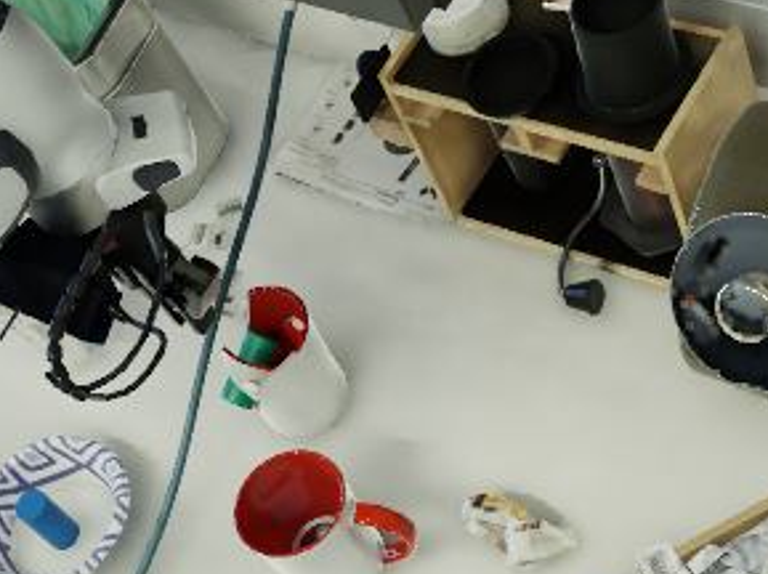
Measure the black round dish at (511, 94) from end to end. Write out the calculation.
Real span ≈ 7.4 cm
Edges: (462, 74), (555, 74)
Span in pixels = 555 - 462 = 93 px
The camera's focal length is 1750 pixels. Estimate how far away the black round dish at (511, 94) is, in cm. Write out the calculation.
Distance = focal length × real span / span in pixels = 1750 × 7.4 / 93 = 139.2 cm
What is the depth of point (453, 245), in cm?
151.3
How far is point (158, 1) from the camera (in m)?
1.785
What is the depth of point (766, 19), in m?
1.275
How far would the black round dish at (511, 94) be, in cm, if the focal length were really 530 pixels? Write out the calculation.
Distance = focal length × real span / span in pixels = 530 × 7.4 / 93 = 42.2 cm
